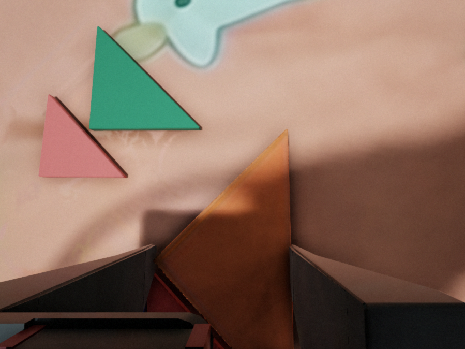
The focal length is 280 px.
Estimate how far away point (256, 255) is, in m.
0.126
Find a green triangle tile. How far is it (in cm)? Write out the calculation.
Pixel: (116, 100)
Edge pixels: (96, 130), (149, 77)
Size in pixels = sqrt((149 - 96)^2 + (130 - 77)^2) = 75 px
True size ≈ 4.0 cm
Depth = focal length * true size / size in pixels = 280 * 4.0 / 75 = 14.9 cm
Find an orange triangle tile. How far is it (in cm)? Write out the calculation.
Pixel: (220, 284)
Edge pixels: (170, 242), (290, 239)
Size in pixels = sqrt((290 - 170)^2 + (242 - 239)^2) = 120 px
True size ≈ 5.5 cm
Depth = focal length * true size / size in pixels = 280 * 5.5 / 120 = 12.8 cm
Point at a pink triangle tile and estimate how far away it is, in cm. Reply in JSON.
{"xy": [68, 149], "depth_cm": 14.4}
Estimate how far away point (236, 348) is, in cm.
11.9
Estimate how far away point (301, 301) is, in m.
0.101
